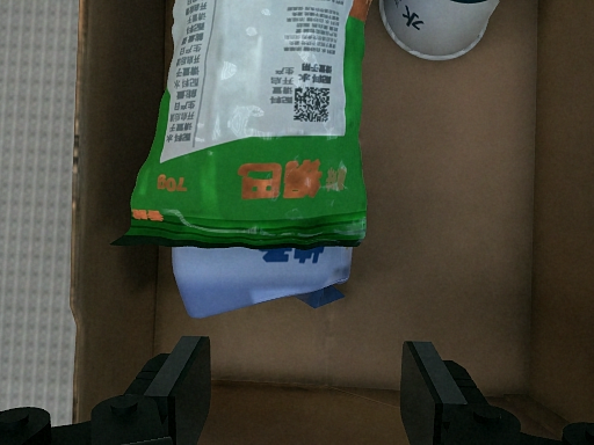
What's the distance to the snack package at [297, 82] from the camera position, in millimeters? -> 231 millimeters
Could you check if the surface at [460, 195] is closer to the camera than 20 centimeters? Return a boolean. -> false
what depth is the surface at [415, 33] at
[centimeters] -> 33.4 centimeters
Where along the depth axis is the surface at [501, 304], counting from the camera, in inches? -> 14.0 inches
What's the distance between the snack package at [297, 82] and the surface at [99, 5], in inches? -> 4.3 inches
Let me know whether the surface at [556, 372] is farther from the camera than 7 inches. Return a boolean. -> true
